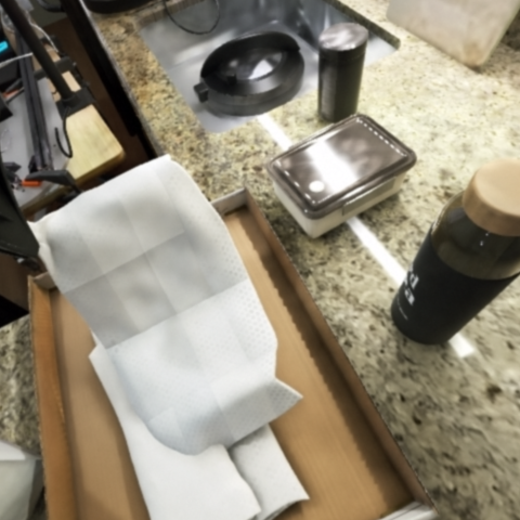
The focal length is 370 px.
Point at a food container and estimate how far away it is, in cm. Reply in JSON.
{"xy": [338, 172], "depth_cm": 46.1}
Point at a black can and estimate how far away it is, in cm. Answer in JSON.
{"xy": [335, 49], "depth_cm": 49.9}
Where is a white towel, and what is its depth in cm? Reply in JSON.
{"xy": [170, 355], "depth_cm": 39.3}
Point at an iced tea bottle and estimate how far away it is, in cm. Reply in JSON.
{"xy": [471, 270], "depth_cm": 26.4}
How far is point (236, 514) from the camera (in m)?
0.325
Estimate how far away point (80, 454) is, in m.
0.407
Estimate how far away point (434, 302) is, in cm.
32.1
